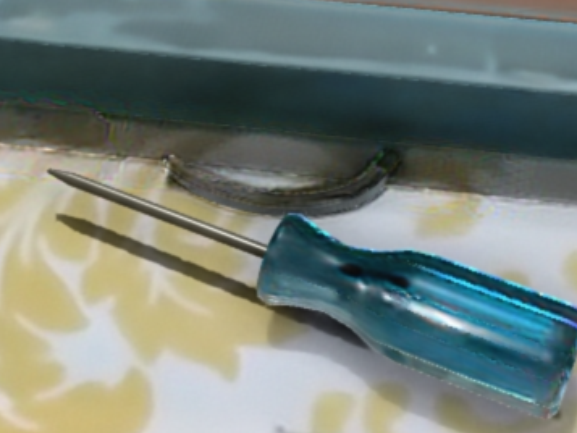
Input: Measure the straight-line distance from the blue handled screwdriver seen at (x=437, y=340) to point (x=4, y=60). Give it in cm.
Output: roughly 10.8 cm
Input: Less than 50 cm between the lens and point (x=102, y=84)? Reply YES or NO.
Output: YES
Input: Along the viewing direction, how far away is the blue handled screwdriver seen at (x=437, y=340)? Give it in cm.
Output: roughly 24.7 cm
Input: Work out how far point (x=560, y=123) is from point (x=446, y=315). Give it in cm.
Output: roughly 5.3 cm
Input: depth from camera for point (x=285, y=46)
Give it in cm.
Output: roughly 27.5 cm
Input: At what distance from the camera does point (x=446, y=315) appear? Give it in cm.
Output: roughly 24.7 cm
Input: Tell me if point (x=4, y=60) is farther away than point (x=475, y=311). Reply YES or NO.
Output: YES
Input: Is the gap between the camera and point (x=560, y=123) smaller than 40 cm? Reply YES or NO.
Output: YES
